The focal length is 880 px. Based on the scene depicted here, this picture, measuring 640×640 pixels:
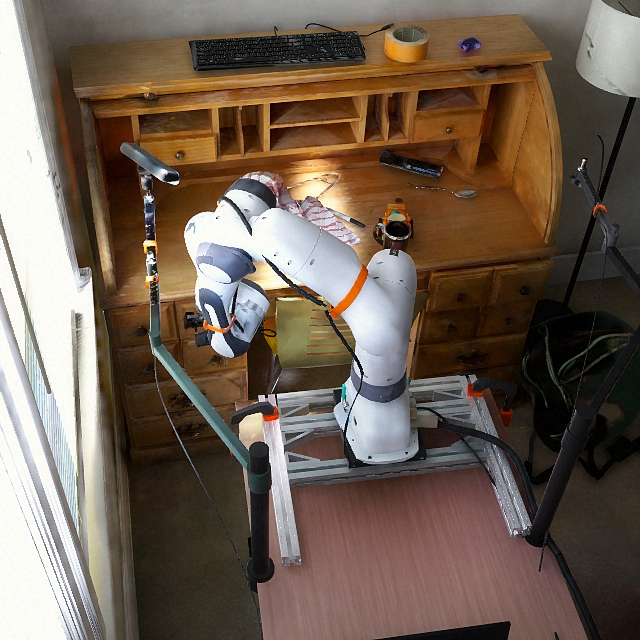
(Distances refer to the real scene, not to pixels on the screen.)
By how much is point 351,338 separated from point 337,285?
0.76m

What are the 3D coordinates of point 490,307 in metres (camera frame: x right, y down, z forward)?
(0.500, -0.037, 2.568)

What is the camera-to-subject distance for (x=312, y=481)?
1.88 meters

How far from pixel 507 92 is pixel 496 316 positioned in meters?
0.66

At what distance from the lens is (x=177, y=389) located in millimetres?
2528

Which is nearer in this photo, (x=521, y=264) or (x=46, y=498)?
(x=46, y=498)

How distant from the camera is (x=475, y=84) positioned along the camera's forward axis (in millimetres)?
2361

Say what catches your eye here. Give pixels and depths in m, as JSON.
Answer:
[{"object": "desk drawer", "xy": [474, 122], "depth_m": 2.504}, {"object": "wooden desk", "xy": [164, 100], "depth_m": 2.220}, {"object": "black keyboard", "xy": [313, 45], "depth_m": 2.303}, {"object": "orange tape roll", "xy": [414, 43], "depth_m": 2.274}]

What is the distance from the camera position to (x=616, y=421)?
2.78 meters

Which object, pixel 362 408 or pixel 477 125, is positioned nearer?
pixel 362 408

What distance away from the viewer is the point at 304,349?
7.943ft

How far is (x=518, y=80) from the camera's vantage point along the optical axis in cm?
238.1

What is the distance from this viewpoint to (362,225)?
8.091 feet

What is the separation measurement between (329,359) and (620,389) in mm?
961

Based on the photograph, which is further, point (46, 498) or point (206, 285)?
point (206, 285)

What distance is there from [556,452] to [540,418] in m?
0.12

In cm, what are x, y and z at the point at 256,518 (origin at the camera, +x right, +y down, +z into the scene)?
(-11.4, 35.8, 157.7)

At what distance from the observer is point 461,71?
7.752 ft
